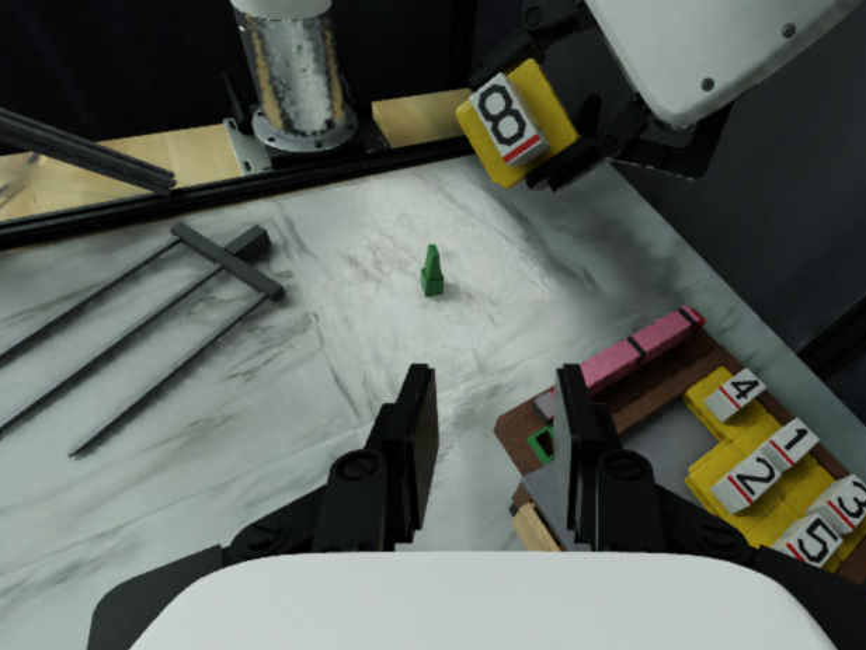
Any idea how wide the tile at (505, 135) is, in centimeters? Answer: 5.2 cm
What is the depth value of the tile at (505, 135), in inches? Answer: 9.1 in
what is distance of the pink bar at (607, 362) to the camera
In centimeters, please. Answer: 35.5 cm
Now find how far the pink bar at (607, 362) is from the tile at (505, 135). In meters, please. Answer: 0.192 m
